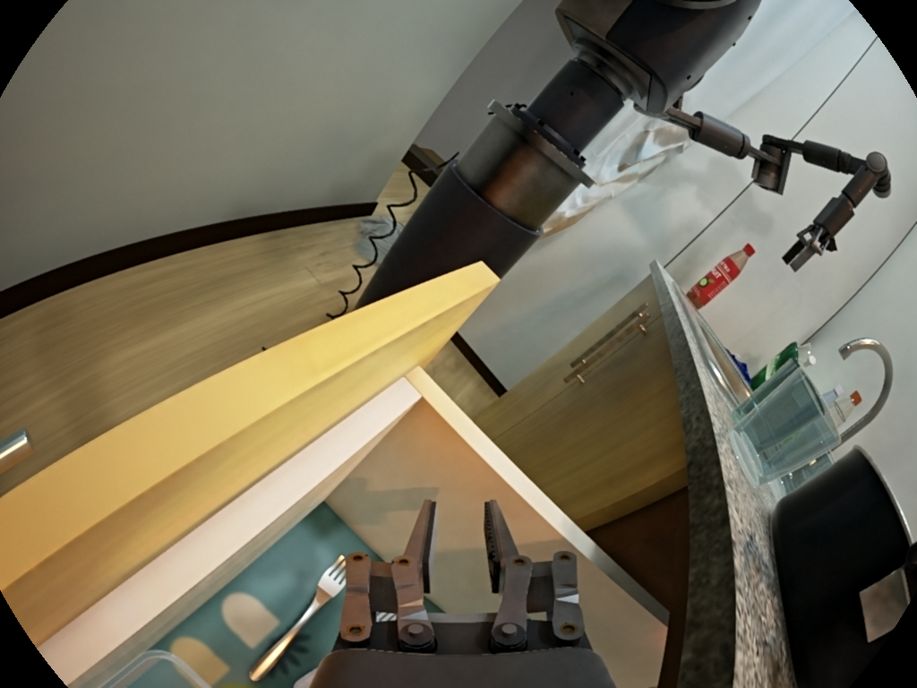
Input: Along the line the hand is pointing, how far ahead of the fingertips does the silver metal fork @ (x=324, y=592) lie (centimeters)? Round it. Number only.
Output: 9
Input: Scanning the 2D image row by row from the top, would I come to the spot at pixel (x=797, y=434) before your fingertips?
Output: yes
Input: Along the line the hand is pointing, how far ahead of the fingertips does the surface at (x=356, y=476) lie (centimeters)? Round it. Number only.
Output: 11
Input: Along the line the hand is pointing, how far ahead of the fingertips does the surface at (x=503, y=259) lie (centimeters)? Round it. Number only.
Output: 30
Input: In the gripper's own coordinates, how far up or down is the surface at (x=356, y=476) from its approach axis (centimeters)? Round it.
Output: down: 2
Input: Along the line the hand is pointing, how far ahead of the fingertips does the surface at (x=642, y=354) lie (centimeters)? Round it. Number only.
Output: 29
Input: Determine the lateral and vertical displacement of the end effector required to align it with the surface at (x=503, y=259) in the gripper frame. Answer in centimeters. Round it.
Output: right: 6, up: 22
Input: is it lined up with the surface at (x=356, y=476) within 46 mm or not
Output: no
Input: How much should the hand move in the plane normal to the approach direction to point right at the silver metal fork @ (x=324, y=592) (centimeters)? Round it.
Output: left: 14, down: 16
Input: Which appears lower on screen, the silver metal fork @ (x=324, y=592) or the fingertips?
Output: the silver metal fork @ (x=324, y=592)
